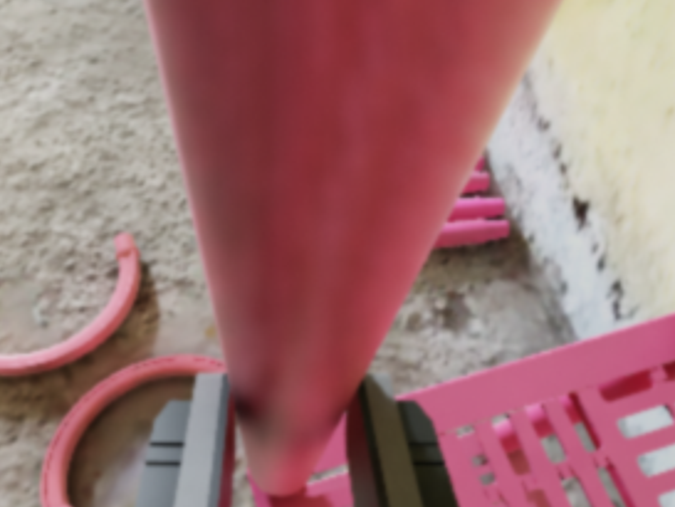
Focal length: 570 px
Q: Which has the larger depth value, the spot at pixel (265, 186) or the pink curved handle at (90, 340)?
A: The pink curved handle at (90, 340)
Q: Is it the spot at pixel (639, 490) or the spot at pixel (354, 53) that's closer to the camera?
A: The spot at pixel (354, 53)
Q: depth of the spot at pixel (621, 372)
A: ~0.253 m
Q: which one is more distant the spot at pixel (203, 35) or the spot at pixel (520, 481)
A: The spot at pixel (520, 481)
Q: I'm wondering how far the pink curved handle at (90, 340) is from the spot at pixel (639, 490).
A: ~0.455 m
